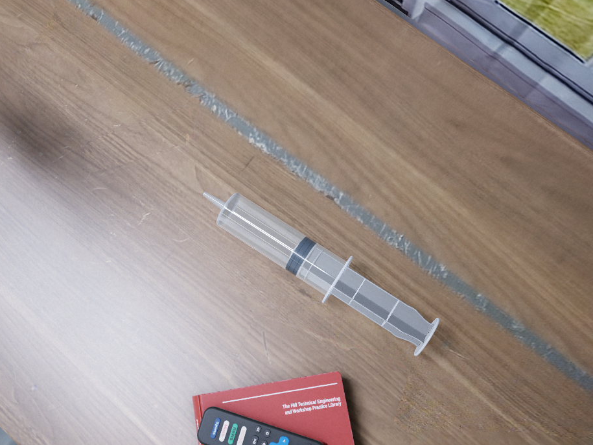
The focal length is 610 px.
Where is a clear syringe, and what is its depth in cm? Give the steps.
Position in the image: (338, 283)
Edges: (219, 212), (432, 334)
Span in the image = sqrt((432 - 219)^2 + (334 - 212)^2) = 245 px
True span: about 28.2 cm
Distance = focal length * true span / span in the image = 610 * 28.2 / 245 = 70.2 cm
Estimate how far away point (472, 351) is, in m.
0.719
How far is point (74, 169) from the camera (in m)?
0.797
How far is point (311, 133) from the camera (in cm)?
79.9
